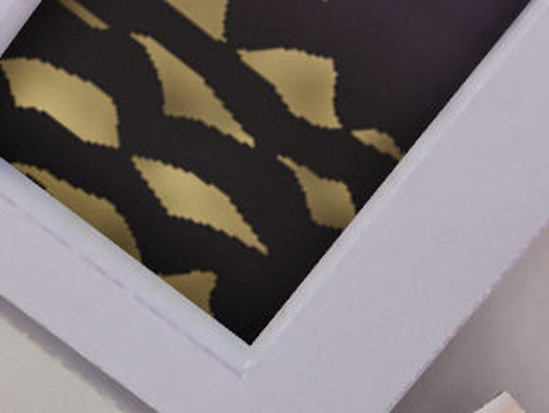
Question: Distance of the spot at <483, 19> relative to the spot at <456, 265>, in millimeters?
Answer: 36mm

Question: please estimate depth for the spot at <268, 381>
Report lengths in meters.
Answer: 0.181m

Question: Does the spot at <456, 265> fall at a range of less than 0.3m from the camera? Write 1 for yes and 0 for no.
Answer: 1

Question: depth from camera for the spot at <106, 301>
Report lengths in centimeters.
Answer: 18.0cm

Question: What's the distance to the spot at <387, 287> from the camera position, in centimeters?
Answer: 17.7cm

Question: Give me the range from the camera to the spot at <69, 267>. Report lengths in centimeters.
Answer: 18.0cm

